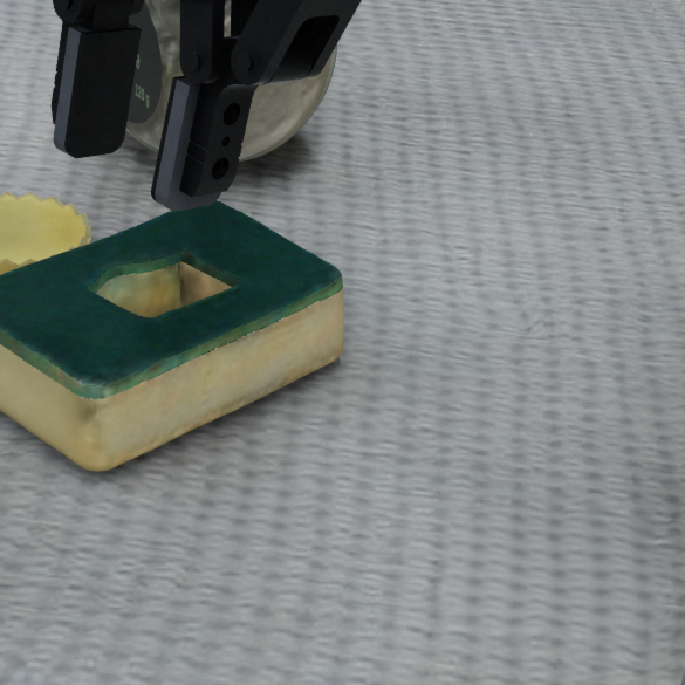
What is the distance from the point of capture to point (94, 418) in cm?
58.2

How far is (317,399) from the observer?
2.095ft

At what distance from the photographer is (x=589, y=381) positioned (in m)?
0.660

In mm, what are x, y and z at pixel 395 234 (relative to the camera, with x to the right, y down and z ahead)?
(19, -39, 734)

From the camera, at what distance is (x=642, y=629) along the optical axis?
1.821 ft

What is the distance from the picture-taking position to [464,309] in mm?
693

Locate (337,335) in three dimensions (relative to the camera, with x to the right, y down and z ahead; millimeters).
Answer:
(-1, -2, 648)

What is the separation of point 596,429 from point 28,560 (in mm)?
186

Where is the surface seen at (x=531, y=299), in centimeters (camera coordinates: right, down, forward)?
(6.5, -1.5, 70.3)

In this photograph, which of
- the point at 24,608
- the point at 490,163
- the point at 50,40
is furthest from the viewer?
the point at 50,40

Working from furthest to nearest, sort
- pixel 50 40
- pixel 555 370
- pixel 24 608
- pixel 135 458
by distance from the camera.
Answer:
1. pixel 50 40
2. pixel 555 370
3. pixel 135 458
4. pixel 24 608

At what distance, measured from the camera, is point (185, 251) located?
0.647 meters

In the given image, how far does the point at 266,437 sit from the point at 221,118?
0.379 feet

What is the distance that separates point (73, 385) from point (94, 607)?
6.9 cm

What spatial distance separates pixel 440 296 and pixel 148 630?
20.4 cm

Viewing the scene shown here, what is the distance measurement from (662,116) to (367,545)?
0.328m

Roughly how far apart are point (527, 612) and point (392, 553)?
4.3cm

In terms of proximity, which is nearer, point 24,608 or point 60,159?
point 24,608

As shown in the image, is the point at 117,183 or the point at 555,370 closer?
the point at 555,370

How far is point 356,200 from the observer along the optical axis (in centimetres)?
75.4

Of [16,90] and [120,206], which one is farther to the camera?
[16,90]

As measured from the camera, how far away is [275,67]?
0.524 meters

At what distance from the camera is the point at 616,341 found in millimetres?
683
